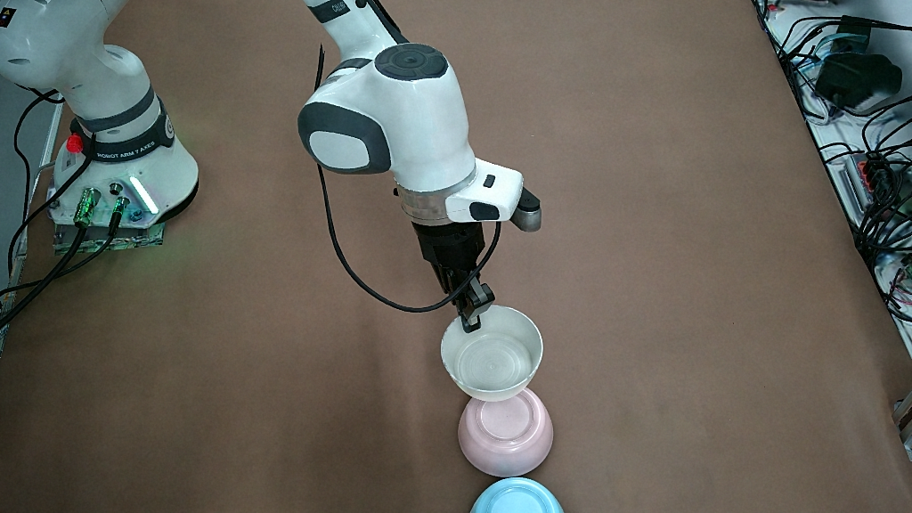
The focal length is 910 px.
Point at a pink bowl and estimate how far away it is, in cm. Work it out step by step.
Pixel: (500, 426)
Edge pixels: (459, 443), (552, 426)
Span in the image = √((552 - 459)² + (443 - 426)²) = 95 px
True span ≈ 11.6 cm
Distance = focal length · true span / span in the image = 910 · 11.6 / 95 = 111.1 cm
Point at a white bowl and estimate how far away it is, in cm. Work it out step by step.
Pixel: (475, 369)
Edge pixels: (457, 316), (527, 385)
Span in the image = √((527 - 457)² + (385 - 316)²) = 98 px
True span ≈ 12.2 cm
Distance = focal length · true span / span in the image = 910 · 12.2 / 98 = 113.3 cm
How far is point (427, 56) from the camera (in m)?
0.888
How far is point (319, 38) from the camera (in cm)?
160.1
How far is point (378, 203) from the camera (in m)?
1.369
